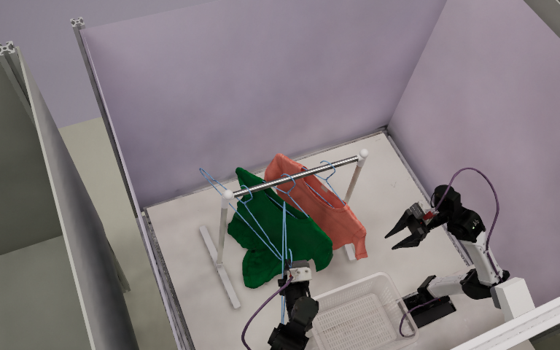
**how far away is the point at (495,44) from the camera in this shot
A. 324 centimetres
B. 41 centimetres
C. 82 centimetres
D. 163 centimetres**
D.

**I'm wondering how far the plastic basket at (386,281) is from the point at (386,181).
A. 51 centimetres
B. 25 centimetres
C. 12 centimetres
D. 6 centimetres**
A.

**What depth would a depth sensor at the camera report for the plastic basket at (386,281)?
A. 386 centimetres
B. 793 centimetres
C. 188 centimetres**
C.

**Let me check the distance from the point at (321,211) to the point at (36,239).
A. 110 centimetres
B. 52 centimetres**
A.

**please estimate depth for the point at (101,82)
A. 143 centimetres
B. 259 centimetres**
A.

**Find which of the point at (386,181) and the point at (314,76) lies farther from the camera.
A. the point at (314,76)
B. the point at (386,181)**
B.

